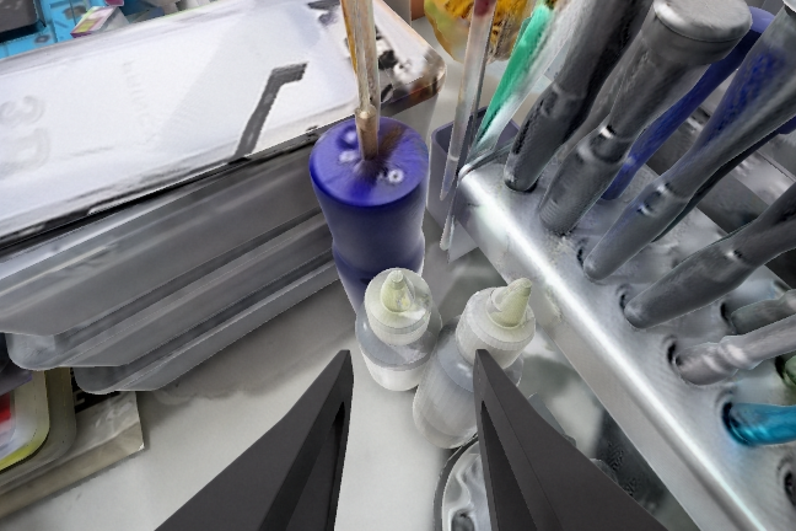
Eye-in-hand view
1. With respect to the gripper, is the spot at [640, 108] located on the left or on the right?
right
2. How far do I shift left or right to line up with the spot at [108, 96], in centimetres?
11 centimetres left
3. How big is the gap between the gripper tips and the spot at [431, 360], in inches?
1 inch
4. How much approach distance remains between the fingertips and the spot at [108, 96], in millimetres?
58 millimetres
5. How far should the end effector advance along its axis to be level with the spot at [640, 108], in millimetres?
14 millimetres
